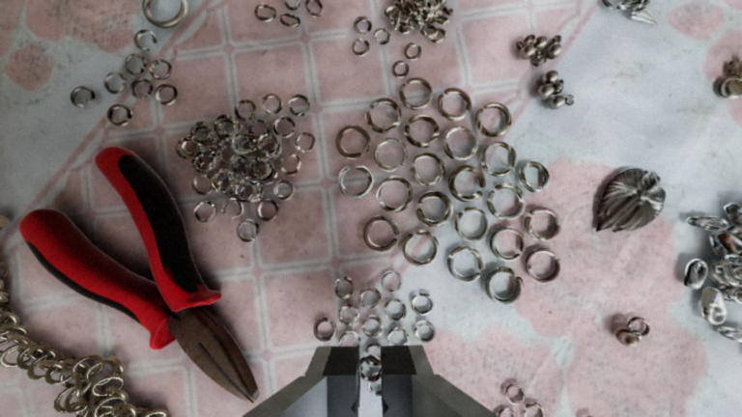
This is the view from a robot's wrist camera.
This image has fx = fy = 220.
gripper line to the dark leaf pendant, vertical (wrist cam):
up: 61 millimeters
gripper line to the large jump ring @ (422, 220), vertical (wrist cam):
up: 51 millimeters
gripper line to the jump ring chain, vertical (wrist cam):
down: 10 millimeters
sideways move to the dark leaf pendant:
right: 114 millimeters
